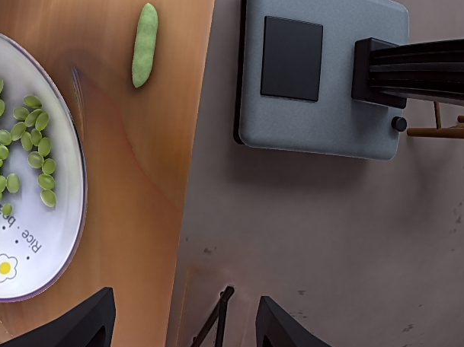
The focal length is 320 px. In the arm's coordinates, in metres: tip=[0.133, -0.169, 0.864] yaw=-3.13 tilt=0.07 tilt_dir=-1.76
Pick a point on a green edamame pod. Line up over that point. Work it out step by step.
Green edamame pod: pixel (140, 73)
Going straight down, the gripper lands at: (195, 115)
Gap right in the image ≈ -0.034 m
Gap up in the image ≈ 0.085 m
Image right, in the arm's axes = (cos(yaw), sin(yaw)) = (cos(-3.13), sin(-3.13)) = (-1.000, -0.012)
Image up, in the arm's axes = (-sin(yaw), cos(yaw)) = (0.012, -1.000)
Move = gap right × image right + gap up × image up = -0.034 × (-1.000, -0.012) + 0.085 × (0.012, -1.000) = (0.035, -0.085) m
Goal = tip + move = (0.133, -0.169) + (0.035, -0.085) = (0.168, -0.254) m
Distance to move = √(0.035² + (-0.085)²) = 0.092 m
Lined up before moving (within 0.02 m)? 0.092 ≥ 0.02, so no
